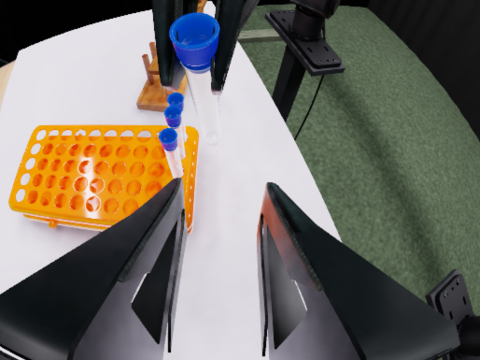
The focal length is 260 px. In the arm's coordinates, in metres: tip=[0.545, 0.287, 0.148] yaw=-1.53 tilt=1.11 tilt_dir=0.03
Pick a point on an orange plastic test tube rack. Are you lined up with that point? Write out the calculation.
Orange plastic test tube rack: pixel (109, 165)
Where the gripper would land, going straight down: (214, 257)
Gap right in the image ≈ -0.126 m
Gap up in the image ≈ 0.085 m
Image right, in the arm's axes = (cos(yaw), sin(yaw)) = (cos(-1.53), sin(-1.53)) = (0.041, -0.999)
Image up, in the arm's axes = (-sin(yaw), cos(yaw)) = (0.999, 0.041)
Move = gap right × image right + gap up × image up = -0.126 × (0.041, -0.999) + 0.085 × (0.999, 0.041) = (0.080, 0.129) m
Goal = tip + move = (0.545, 0.287) + (0.080, 0.129) = (0.625, 0.416) m
Distance to move = √(0.080² + 0.129²) = 0.152 m
Lined up (within 0.02 m)? 0.152 ≥ 0.02, so no
